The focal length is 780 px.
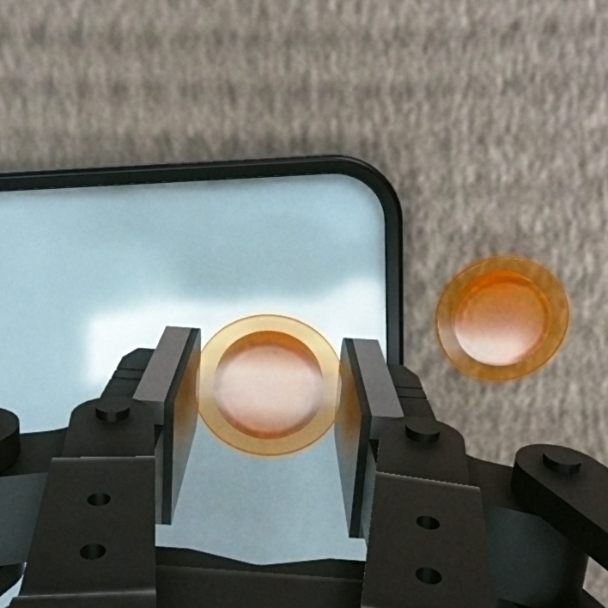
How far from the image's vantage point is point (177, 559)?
3.38 inches

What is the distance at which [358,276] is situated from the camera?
17.9 cm

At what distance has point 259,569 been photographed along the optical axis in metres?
0.09

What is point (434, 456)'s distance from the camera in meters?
0.11

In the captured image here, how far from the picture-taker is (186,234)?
17.5 centimetres

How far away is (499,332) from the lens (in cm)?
18.0

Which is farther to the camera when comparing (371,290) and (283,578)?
(371,290)

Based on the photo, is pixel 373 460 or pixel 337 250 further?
pixel 337 250

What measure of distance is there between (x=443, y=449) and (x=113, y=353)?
0.10 meters

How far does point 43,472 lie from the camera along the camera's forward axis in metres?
0.11

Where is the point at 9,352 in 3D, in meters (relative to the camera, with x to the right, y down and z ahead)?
(-0.070, 0.012, 0.183)

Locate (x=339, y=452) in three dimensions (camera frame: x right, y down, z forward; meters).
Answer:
(0.007, 0.028, 0.149)

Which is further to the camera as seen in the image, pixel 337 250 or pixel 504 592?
pixel 337 250

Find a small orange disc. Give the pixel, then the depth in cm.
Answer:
(246, 410), 15.4 cm

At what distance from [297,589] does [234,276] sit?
4.09 inches

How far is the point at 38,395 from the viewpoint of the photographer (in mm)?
186

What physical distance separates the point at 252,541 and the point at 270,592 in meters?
0.12

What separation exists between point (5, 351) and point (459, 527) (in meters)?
0.13
